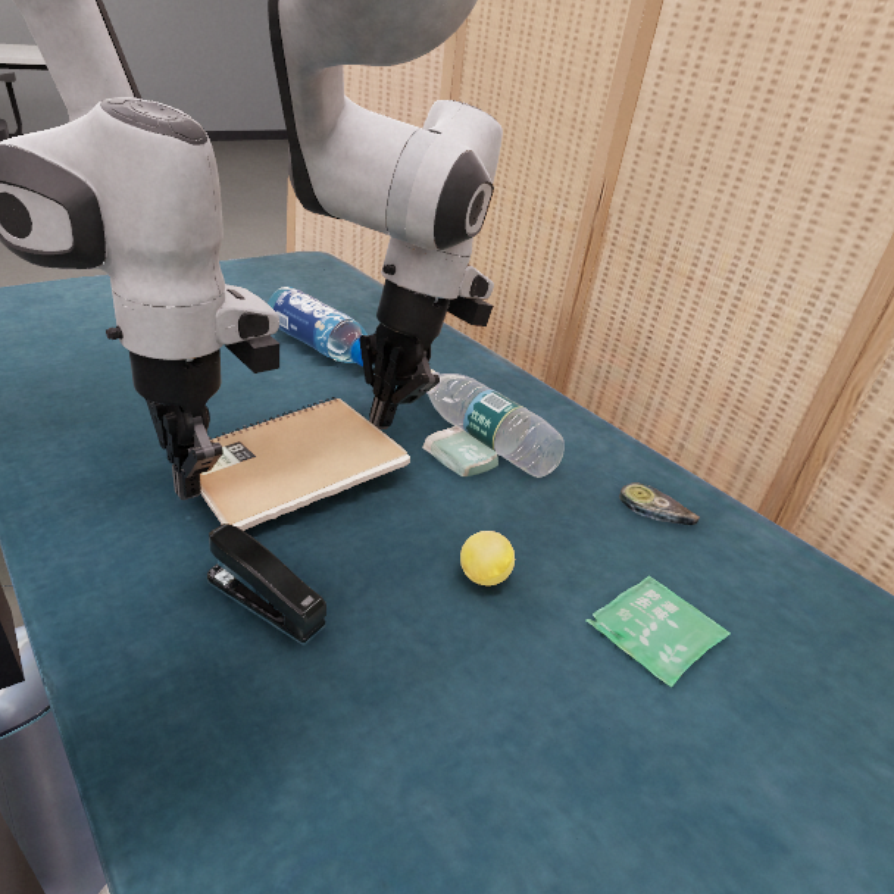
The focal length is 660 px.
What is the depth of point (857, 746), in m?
0.518
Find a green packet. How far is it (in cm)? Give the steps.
Position in the image: (634, 621)
Opposite edges: (618, 595), (697, 658)
Size in the image = sqrt((697 - 618)^2 + (658 - 595)^2) = 101 px
Real size ≈ 8.7 cm
Distance from the camera = focal length * real size / size in the image = 660 * 8.7 / 101 = 56.9 cm
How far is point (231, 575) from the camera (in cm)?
59.5
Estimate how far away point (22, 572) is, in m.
0.588
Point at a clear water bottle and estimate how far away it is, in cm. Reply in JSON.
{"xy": [543, 441], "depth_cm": 74.0}
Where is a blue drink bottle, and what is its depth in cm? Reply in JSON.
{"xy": [334, 324], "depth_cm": 94.0}
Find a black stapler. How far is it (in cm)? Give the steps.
Position in the image: (235, 569)
Opposite edges: (208, 545), (324, 623)
Size in the image = sqrt((324 - 208)^2 + (623 - 545)^2) = 140 px
Real size ≈ 12.0 cm
Distance from the camera = focal length * real size / size in the image = 660 * 12.0 / 140 = 56.6 cm
